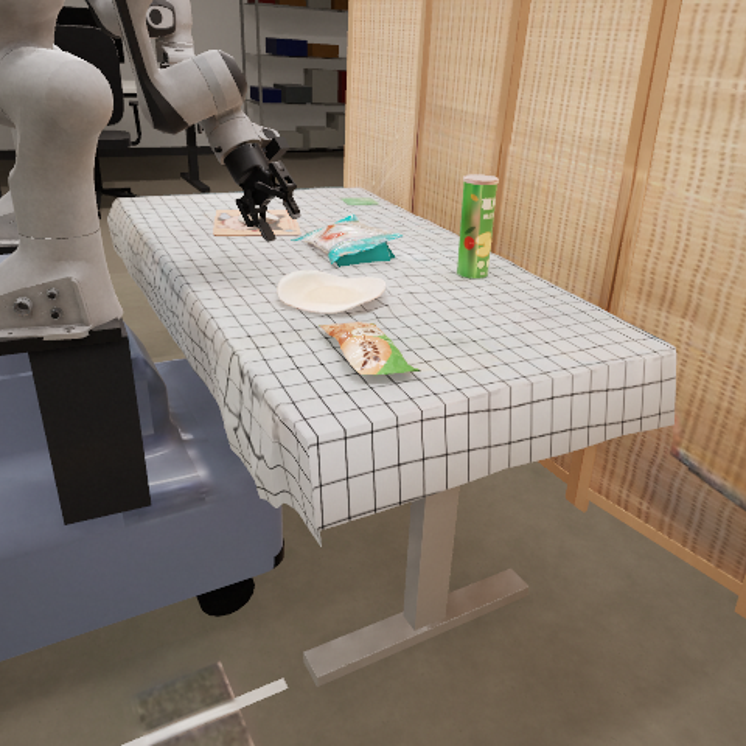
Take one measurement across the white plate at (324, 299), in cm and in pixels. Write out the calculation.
True span ≈ 18.1 cm
Edge pixels: (276, 287), (374, 298)
Span in pixels = sqrt((374 - 276)^2 + (298 - 287)^2) = 99 px
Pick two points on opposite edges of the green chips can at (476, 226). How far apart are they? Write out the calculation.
True span ≈ 19.3 cm
Edge pixels: (471, 279), (480, 185)
Span in pixels = sqrt((480 - 471)^2 + (279 - 185)^2) = 94 px
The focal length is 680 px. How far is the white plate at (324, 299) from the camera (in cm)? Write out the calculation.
Distance = focal length * true span / span in pixels = 680 * 18.1 / 99 = 124.3 cm
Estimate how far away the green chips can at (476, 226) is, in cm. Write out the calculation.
Distance = focal length * true span / span in pixels = 680 * 19.3 / 94 = 139.6 cm
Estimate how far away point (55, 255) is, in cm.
98.1
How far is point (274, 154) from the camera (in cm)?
129.4
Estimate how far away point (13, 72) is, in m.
0.864
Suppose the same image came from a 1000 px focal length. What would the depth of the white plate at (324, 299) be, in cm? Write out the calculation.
Distance = focal length * true span / span in pixels = 1000 * 18.1 / 99 = 182.8 cm
